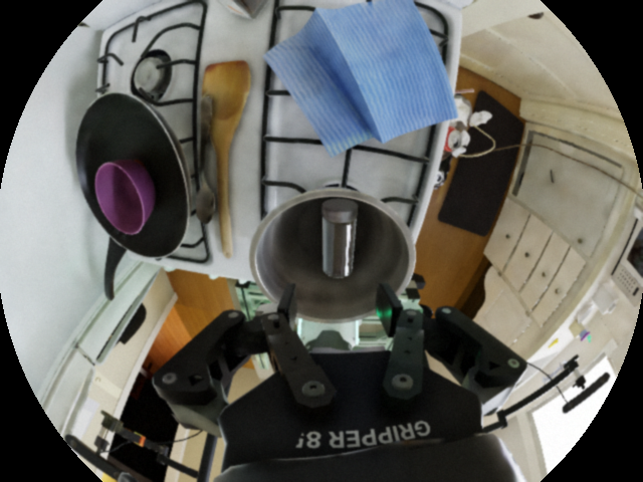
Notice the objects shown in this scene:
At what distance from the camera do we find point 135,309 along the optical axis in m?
0.495

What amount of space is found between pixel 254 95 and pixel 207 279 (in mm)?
1780

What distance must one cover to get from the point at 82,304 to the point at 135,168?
389 mm

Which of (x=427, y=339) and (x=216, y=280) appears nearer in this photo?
(x=427, y=339)

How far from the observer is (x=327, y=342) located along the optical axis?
467 mm

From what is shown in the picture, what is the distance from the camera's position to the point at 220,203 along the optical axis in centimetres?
31.3

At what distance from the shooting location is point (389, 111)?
19.4 centimetres

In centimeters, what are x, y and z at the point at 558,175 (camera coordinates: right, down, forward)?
(129.7, -36.1, 69.4)

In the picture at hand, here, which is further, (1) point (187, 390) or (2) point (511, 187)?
(2) point (511, 187)

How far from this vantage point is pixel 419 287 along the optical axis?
0.633 m

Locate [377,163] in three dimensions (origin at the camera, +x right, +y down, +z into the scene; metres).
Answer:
(0.081, -0.113, 0.306)

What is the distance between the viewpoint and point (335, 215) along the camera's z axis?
248 millimetres

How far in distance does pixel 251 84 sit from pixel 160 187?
0.197m

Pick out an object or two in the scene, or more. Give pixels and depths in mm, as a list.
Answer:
- purple bowl [128, 197]: 277 mm
- blue cloth [354, 49]: 157 mm
- stove grate [148, 98]: 202 mm
- drawer [499, 255]: 1235 mm
- spice jar [335, 236]: 263 mm

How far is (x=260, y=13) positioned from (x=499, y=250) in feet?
5.747

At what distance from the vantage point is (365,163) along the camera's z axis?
30.7cm

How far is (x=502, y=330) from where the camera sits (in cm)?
108.2

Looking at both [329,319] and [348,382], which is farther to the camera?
[329,319]
